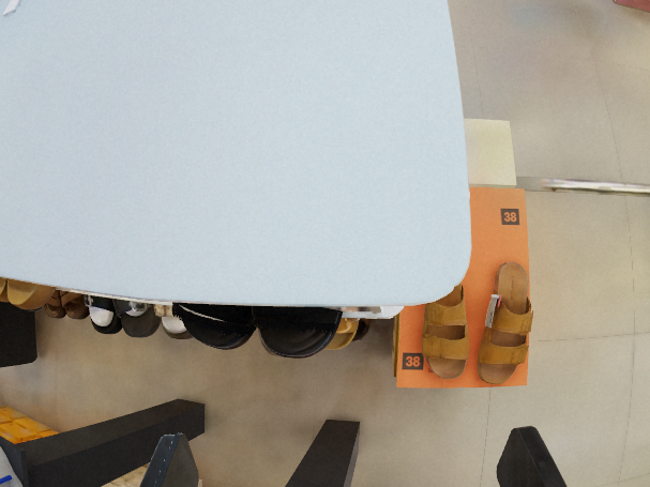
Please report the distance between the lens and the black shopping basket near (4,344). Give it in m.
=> 1.22
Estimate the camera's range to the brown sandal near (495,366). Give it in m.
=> 0.70
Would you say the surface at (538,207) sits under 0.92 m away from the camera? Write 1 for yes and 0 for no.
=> 0
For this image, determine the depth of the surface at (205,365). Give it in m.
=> 1.34
